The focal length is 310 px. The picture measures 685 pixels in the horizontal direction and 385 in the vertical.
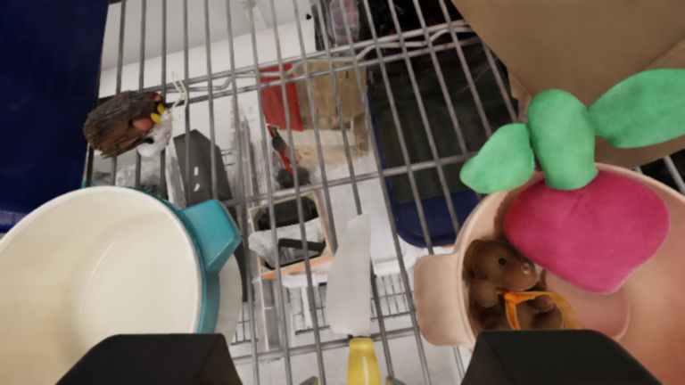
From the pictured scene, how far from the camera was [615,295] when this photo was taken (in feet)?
0.531

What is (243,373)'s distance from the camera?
858mm

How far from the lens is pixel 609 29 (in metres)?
0.153

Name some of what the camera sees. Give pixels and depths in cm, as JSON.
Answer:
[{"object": "magenta plush beet", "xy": [552, 216], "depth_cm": 13.6}, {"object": "toy knife", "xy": [349, 261], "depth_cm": 19.2}, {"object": "brown shaggy toy", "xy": [126, 120], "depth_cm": 19.8}]

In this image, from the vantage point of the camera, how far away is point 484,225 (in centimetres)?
17.9

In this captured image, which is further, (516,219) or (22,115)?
(22,115)

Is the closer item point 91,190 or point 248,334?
point 91,190

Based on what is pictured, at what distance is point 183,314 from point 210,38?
128.6cm

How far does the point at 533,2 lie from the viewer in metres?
0.185

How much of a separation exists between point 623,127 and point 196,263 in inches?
7.47

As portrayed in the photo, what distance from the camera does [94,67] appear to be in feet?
0.822

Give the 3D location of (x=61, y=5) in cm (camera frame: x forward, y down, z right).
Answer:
(22.6, -13.8, -20.9)

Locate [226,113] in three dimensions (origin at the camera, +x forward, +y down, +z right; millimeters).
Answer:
(1117, -289, -426)

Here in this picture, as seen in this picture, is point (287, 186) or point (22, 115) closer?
point (22, 115)

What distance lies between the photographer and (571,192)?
0.135 m

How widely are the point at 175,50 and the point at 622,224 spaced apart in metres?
1.463

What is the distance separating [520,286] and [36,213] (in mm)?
255

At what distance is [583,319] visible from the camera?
16.0cm
